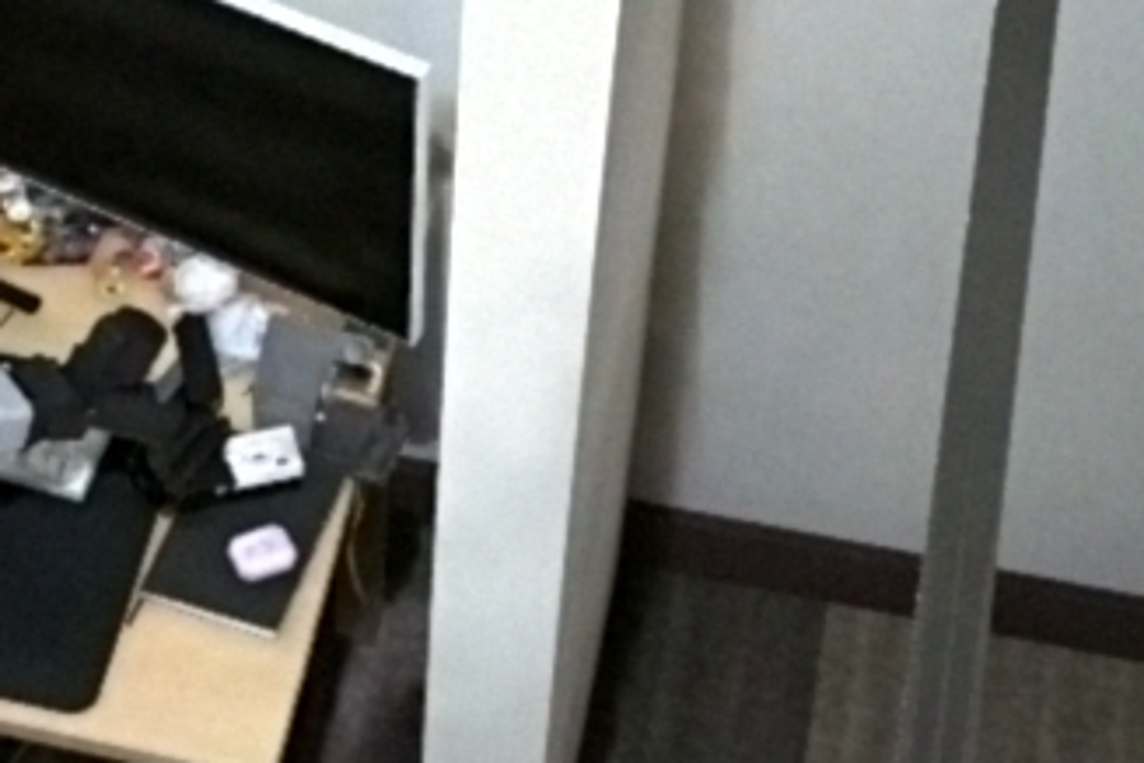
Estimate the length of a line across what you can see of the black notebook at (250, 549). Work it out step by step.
Actual size ≈ 14.6 cm
Edges: (175, 516), (307, 575)
Size in pixels = sqrt((307 - 175)^2 + (575 - 516)^2) = 145 px
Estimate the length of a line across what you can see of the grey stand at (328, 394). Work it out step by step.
Actual size ≈ 15.7 cm
Edges: (254, 378), (401, 411)
Size in pixels = sqrt((401 - 254)^2 + (411 - 378)^2) = 151 px
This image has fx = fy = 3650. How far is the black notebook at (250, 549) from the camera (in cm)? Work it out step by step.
Distance = focal length * actual size / size in pixels = 3650 * 14.6 / 145 = 367.5 cm
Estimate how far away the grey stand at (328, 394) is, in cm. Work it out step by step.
Distance = focal length * actual size / size in pixels = 3650 * 15.7 / 151 = 379.5 cm
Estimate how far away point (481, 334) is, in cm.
316.9
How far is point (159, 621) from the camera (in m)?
3.552
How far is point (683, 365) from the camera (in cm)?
422.8
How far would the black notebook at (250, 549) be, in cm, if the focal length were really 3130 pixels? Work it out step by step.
Distance = focal length * actual size / size in pixels = 3130 * 14.6 / 145 = 315.2 cm
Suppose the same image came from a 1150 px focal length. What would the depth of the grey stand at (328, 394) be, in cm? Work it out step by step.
Distance = focal length * actual size / size in pixels = 1150 * 15.7 / 151 = 119.6 cm
